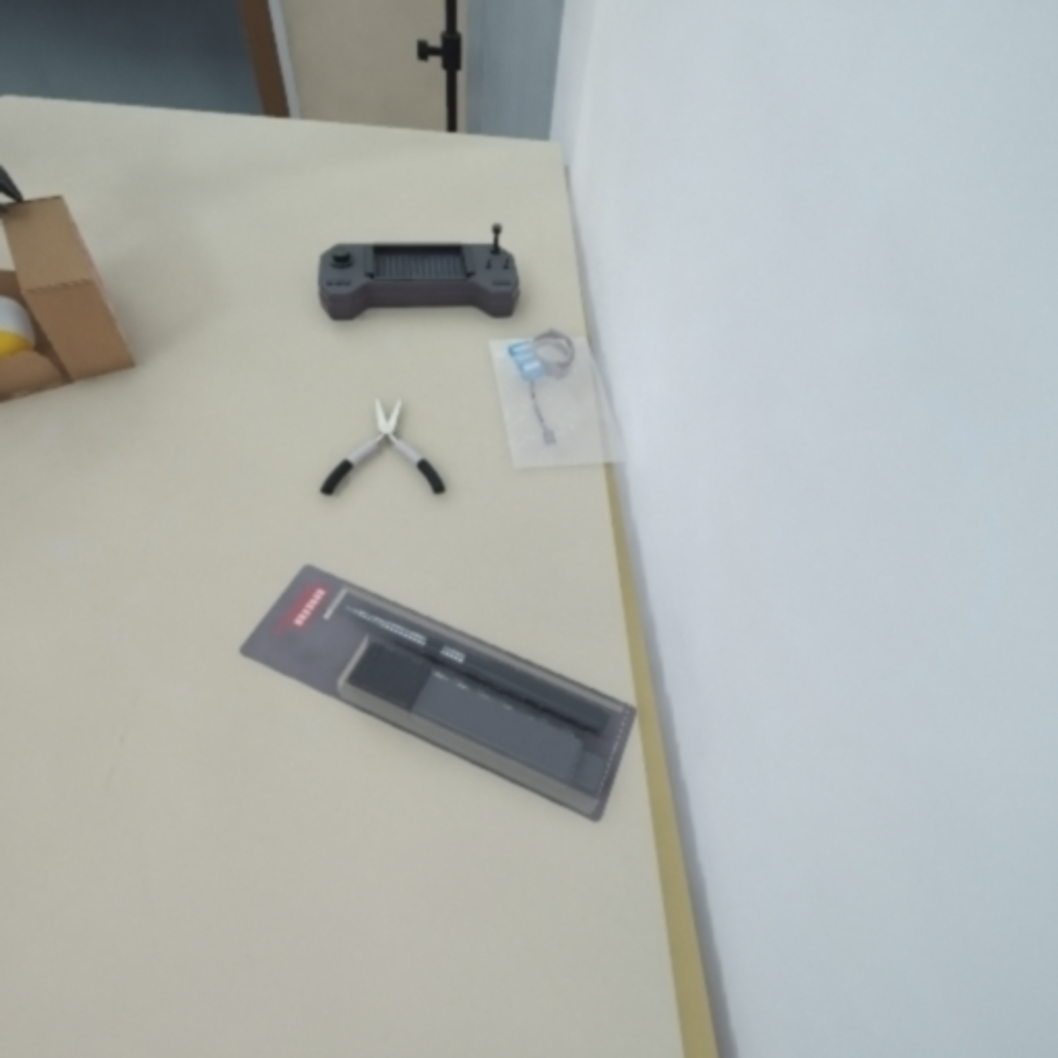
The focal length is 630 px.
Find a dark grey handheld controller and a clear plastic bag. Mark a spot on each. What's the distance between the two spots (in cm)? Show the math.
Dark grey handheld controller: at (344, 267), depth ≈ 68.7 cm
Clear plastic bag: at (538, 430), depth ≈ 60.8 cm
Difference in the image plane ≈ 28.2 cm
Depth difference = 68.7 − 60.8 = 7.9 cm
Distance = √(difference in the image plane² + depth difference²) = √(28.2² + 7.9²) = 29.3 cm
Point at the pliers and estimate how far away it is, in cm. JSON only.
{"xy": [333, 480], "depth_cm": 54.8}
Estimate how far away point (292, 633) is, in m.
0.47
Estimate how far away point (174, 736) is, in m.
0.42
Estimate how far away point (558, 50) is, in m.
1.06
